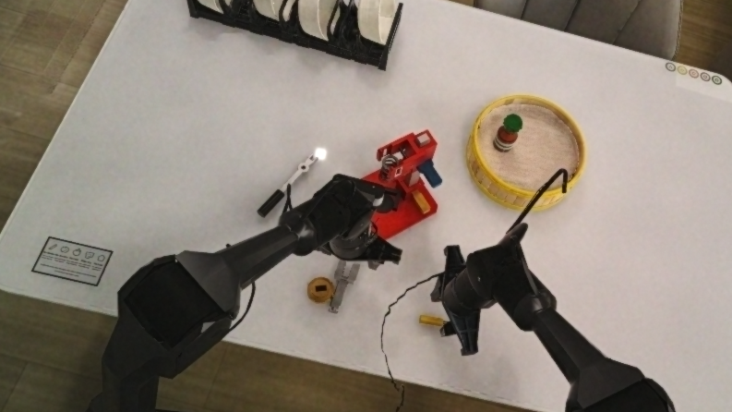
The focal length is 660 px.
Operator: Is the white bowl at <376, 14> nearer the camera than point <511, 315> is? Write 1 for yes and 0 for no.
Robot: 0
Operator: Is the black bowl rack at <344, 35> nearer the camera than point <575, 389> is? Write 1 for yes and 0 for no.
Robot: 0
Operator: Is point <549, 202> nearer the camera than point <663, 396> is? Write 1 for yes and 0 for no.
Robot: 0
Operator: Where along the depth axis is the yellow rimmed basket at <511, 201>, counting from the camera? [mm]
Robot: From the lens, the yellow rimmed basket at <511, 201> is about 1174 millimetres away.
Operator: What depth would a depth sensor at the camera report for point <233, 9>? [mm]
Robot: Point <233, 9> appears at a camera distance of 1297 millimetres.
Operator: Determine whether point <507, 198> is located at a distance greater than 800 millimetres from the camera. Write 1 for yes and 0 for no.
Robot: 1
